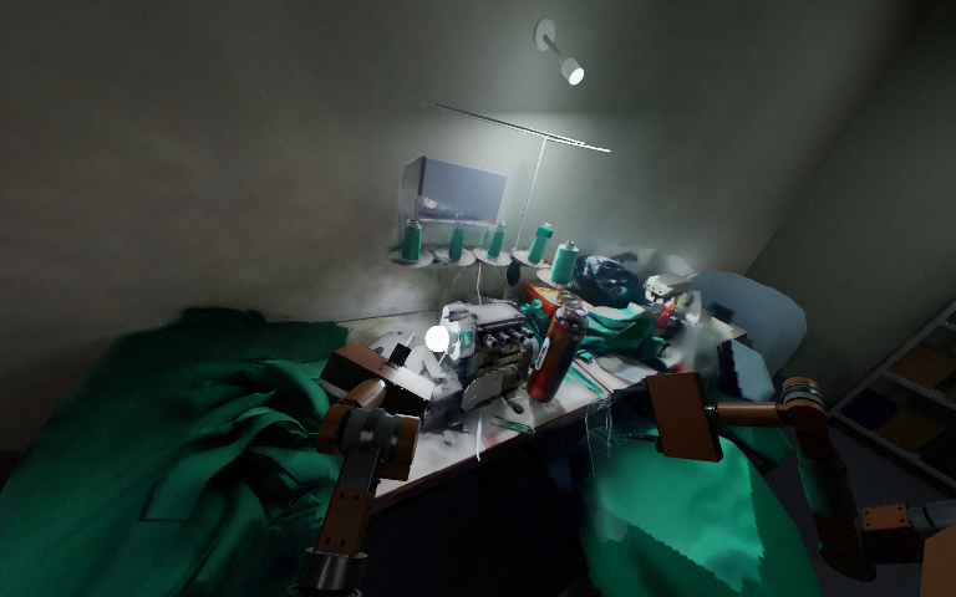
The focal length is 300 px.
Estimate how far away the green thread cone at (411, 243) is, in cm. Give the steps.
Physical span ~ 11.9 cm
Opposite edges: (410, 261), (414, 220)
Span in the image = sqrt((414 - 410)**2 + (261 - 220)**2) = 41 px
Depth = focal length * physical span / span in the image = 300 * 11.9 / 41 = 87.1 cm
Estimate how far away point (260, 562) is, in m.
0.421
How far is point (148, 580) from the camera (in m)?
0.357
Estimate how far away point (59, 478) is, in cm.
42.1
